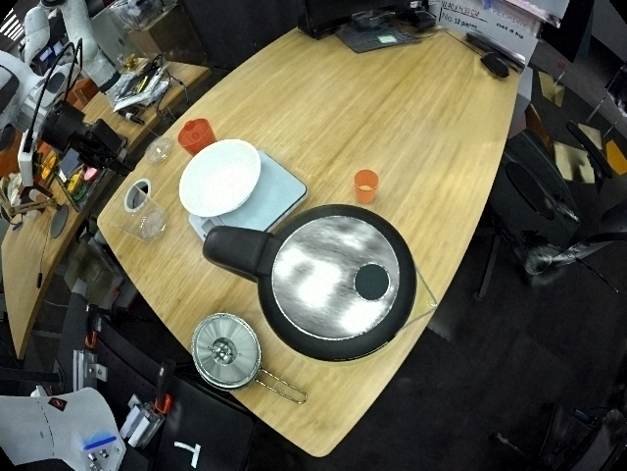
The estimated depth of the white bowl at (211, 180) from the camera is 18.4 in.
Of the black chair at (531, 215) and the surface at (410, 122), the camera is farther from the black chair at (531, 215).
Judging by eye, the surface at (241, 60) is 67.3 in from the camera.
Judging by eye, the glass kettle at (328, 294) is 6.6 in from the camera.
The direct distance between the white bowl at (211, 180) and the glass kettle at (328, 294) works out to 15.4 in.
Measured point to point, the surface at (217, 169) and the black chair at (531, 215) are 37.0 in apart.
